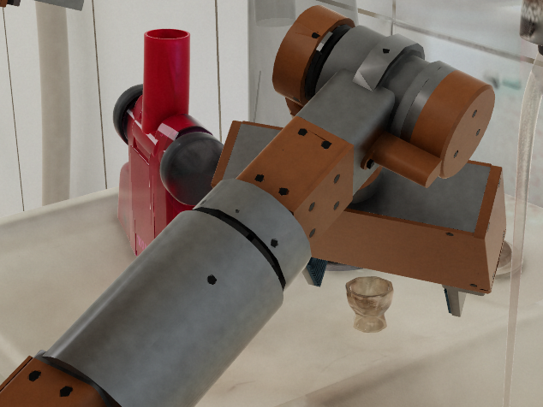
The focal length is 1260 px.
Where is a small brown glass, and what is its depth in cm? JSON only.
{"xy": [366, 291], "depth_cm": 92.4}
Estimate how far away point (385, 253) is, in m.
0.733
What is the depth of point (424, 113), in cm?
53.7
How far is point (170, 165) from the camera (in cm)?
91.1
